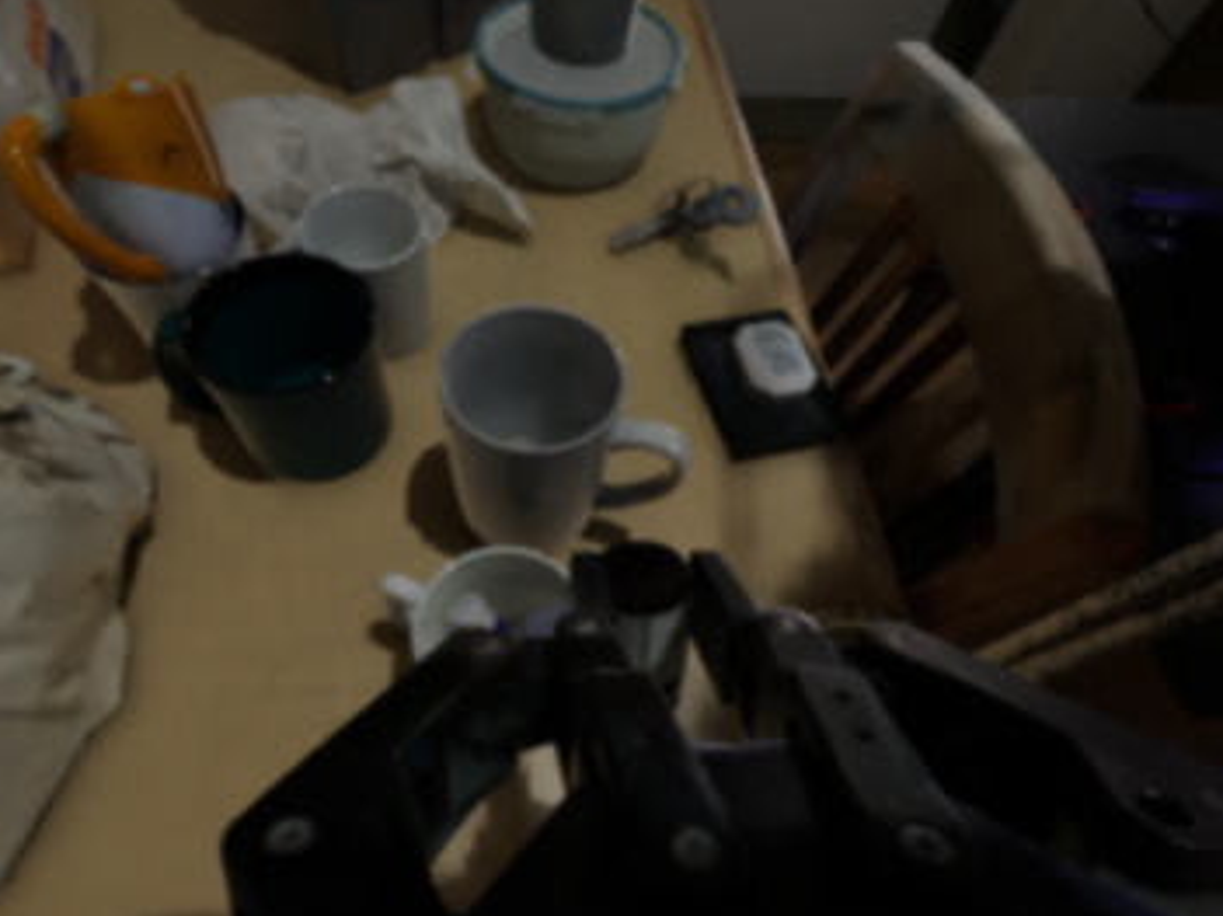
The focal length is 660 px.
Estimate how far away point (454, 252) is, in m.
0.52
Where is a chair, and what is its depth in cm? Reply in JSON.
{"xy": [1047, 283], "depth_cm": 39.5}
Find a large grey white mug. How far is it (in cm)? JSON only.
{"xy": [541, 496], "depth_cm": 32.6}
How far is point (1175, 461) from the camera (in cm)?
44.3
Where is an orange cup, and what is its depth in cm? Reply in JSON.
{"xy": [130, 151], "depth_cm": 33.5}
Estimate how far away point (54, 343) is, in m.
0.45
